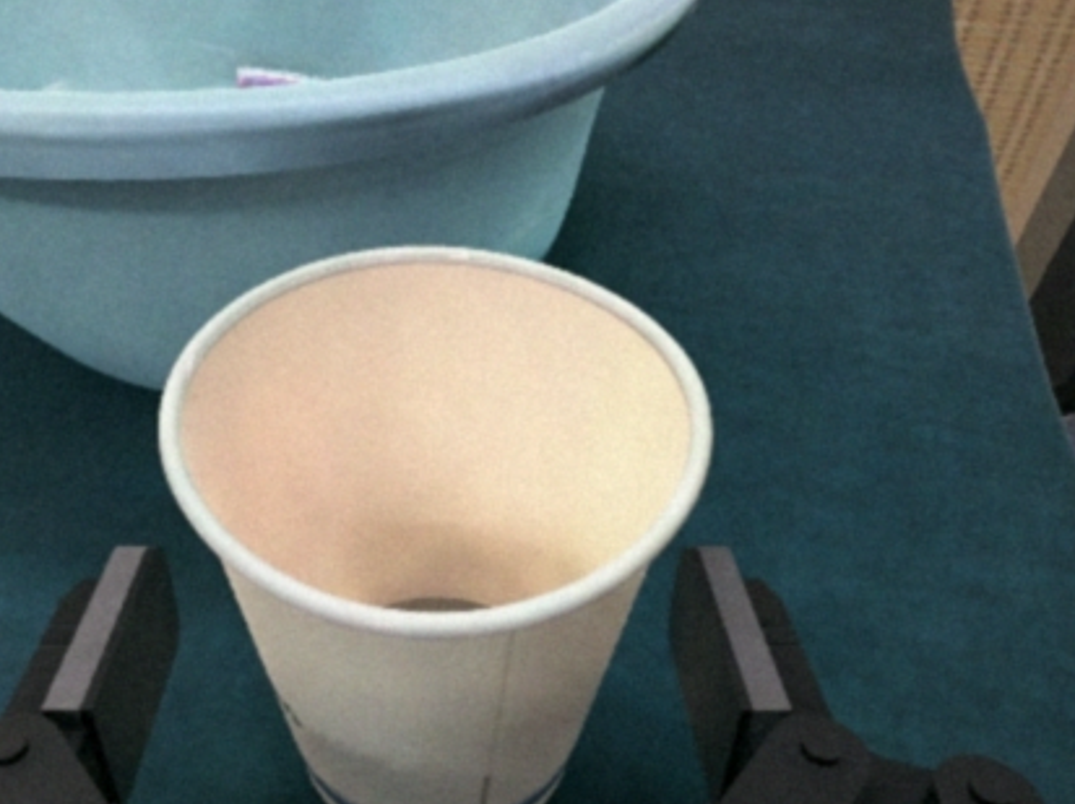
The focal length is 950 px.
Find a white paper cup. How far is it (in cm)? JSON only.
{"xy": [493, 516], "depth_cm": 18.6}
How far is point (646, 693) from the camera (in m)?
0.195
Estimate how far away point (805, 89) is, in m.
0.395
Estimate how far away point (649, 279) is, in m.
0.298
